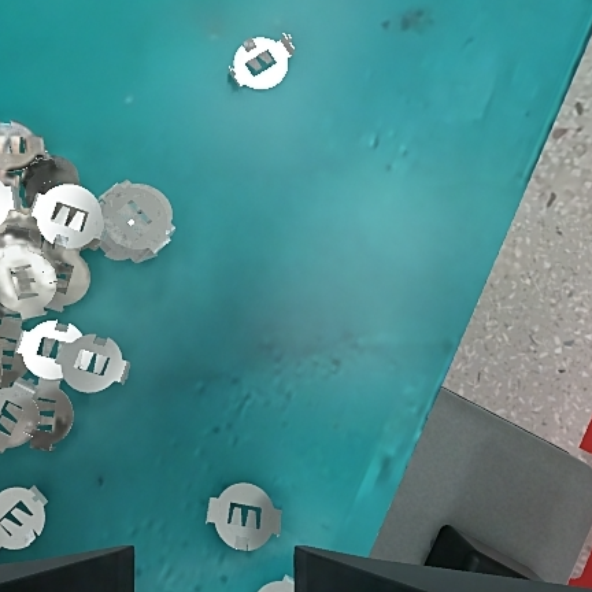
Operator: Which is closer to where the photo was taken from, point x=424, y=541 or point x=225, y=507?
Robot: Point x=225, y=507.
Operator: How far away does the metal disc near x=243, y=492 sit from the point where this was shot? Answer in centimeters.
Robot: 15.0cm.
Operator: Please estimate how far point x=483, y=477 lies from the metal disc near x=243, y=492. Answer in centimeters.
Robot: 64.8cm.
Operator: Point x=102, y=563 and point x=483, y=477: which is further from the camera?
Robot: Point x=483, y=477.
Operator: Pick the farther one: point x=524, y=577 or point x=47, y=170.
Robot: Point x=524, y=577.
